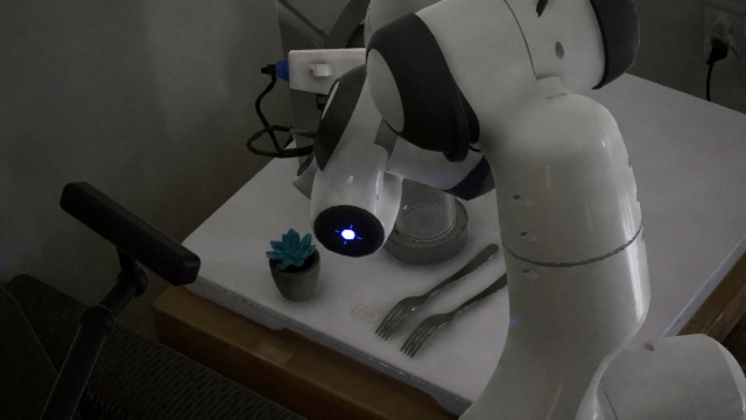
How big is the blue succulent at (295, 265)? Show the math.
Physical size ≈ 8.4 cm
Endpoints: (283, 234), (309, 298)
Size in the image = √((309 − 283)² + (298 − 234)²) = 69 px
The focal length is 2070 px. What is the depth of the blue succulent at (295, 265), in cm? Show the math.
Depth = focal length × physical size ÷ size in the image = 2070 × 8.4 ÷ 69 = 252.0 cm
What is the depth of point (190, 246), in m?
2.590
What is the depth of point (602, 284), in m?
1.575
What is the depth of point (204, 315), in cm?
255.5
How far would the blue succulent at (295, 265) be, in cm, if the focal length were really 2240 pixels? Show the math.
Depth = focal length × physical size ÷ size in the image = 2240 × 8.4 ÷ 69 = 272.7 cm
